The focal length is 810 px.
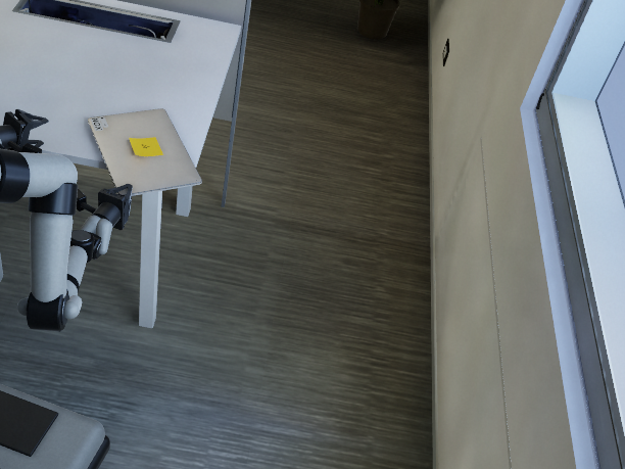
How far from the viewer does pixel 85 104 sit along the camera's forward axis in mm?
2271

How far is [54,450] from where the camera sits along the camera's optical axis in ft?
7.345

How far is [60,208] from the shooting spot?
1536 mm

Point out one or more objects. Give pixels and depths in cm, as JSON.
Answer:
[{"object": "yellow sticky note", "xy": [142, 147], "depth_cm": 215.2}, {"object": "closed silver laptop", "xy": [147, 180], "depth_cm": 206.7}]

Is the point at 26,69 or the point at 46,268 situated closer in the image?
the point at 46,268

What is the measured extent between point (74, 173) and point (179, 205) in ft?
5.412

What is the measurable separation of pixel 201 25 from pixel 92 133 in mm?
672

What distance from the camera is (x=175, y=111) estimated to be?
2.315 metres

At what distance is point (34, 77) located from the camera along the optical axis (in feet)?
7.614

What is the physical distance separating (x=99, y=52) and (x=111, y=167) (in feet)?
1.806

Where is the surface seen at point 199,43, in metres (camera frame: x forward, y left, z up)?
(2.586, 0.360, 0.609)

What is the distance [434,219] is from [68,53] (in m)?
1.671

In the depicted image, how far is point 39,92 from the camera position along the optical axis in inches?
89.58

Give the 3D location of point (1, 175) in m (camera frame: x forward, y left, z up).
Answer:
(1.397, 0.535, 0.102)

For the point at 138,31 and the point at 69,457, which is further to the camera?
the point at 138,31

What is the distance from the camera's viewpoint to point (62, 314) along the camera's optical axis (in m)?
1.582

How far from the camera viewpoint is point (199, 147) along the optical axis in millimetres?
2221

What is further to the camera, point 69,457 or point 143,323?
point 143,323
